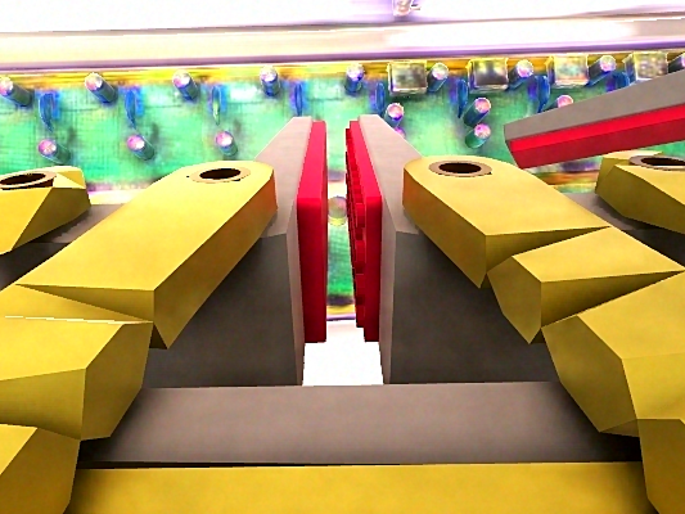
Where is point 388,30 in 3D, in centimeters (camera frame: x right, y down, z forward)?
(1.7, -8.5, 17.1)

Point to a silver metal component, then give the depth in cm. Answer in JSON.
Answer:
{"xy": [414, 71], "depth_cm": 16.5}

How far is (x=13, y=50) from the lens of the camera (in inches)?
6.36

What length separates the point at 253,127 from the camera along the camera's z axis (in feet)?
0.552

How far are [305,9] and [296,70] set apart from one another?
2.2cm

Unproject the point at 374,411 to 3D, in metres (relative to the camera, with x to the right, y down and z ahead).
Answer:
(0.002, 0.008, 0.023)

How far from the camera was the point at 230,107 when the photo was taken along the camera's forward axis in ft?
0.552

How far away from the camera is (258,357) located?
1.88 inches

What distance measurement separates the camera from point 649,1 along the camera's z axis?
0.175 metres

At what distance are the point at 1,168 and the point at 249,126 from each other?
0.301 ft

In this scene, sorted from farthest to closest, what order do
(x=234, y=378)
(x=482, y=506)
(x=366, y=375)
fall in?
(x=366, y=375) → (x=234, y=378) → (x=482, y=506)

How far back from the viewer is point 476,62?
16.9cm

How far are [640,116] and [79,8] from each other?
183mm

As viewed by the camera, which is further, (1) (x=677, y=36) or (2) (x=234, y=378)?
(1) (x=677, y=36)

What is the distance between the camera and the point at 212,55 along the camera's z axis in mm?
166

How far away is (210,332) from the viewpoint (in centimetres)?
4.6

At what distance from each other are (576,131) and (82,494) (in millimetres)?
123

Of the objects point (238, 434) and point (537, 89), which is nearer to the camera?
point (238, 434)
